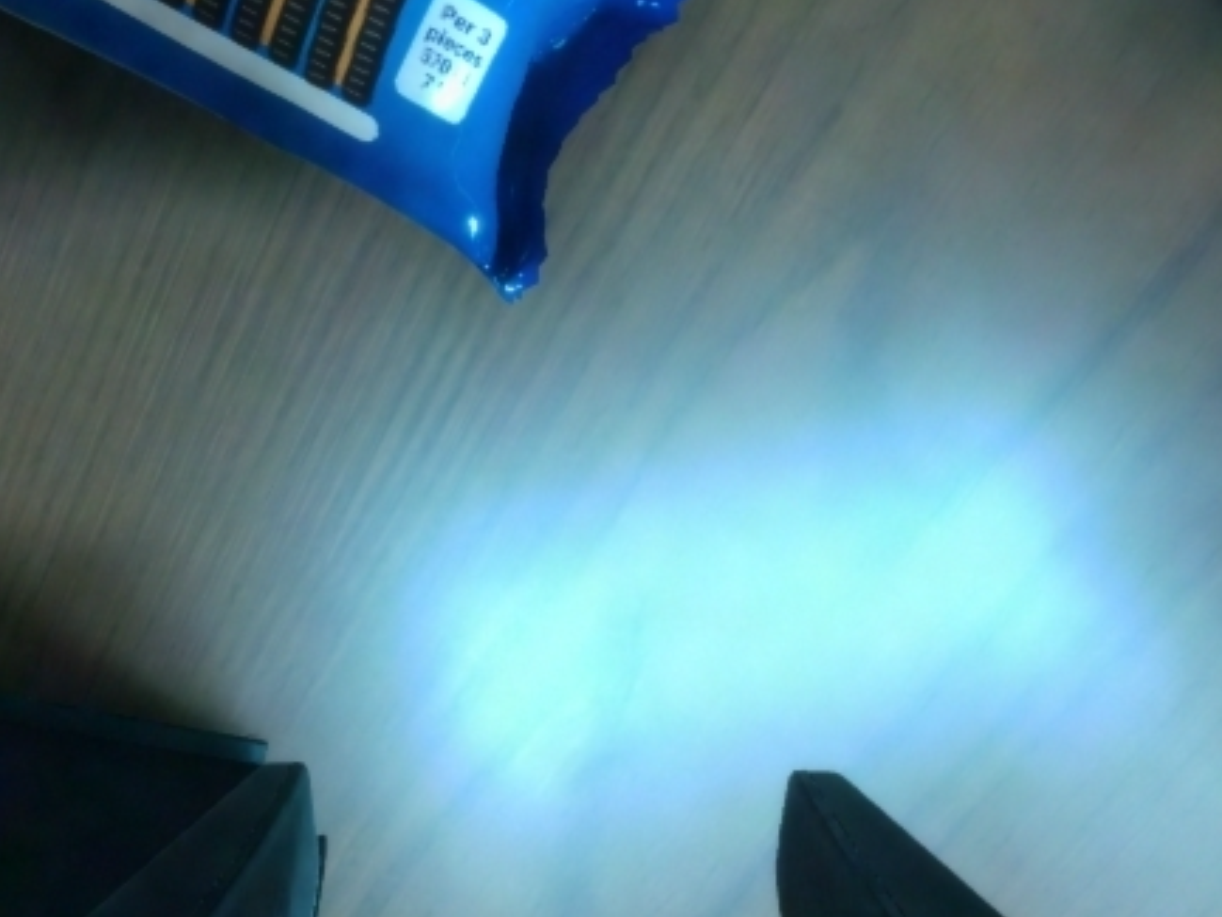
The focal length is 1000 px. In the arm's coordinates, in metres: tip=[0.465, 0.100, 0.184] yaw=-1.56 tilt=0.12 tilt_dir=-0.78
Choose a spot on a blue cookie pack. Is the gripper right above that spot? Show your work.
Blue cookie pack: at (365, 38)
Where the gripper would land: (497, 462)
Error right in the picture ~ -0.018 m
Error up in the picture ~ 0.071 m
Picture right, in the arm's axes = (cos(yaw), sin(yaw)) = (cos(-1.56), sin(-1.56)) = (0.011, -1.000)
Picture up, in the arm's axes = (-sin(yaw), cos(yaw)) = (1.000, 0.011)
Move = error right * picture right + error up * picture up = -0.018 * (0.011, -1.000) + 0.071 * (1.000, 0.011) = (0.071, 0.019) m
Target = tip + move = (0.465, 0.100) + (0.071, 0.019) = (0.536, 0.119) m
Length of the move = sqrt(0.071**2 + 0.019**2) = 0.073 m
Lined up (within 0.02 m)? 0.073 >= 0.02, so no
